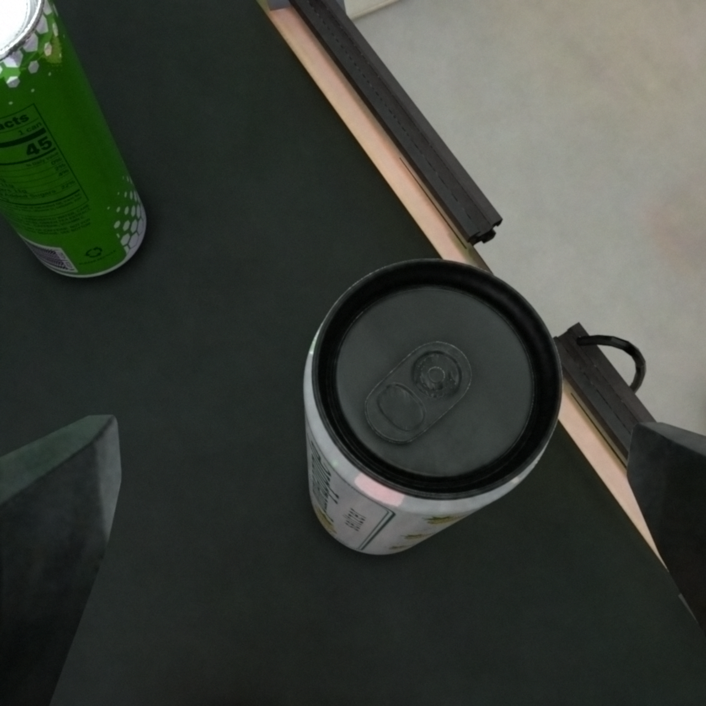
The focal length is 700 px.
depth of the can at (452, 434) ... 14.8 centimetres
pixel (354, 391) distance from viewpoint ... 15.0 centimetres
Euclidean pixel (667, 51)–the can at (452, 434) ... 160.5 centimetres
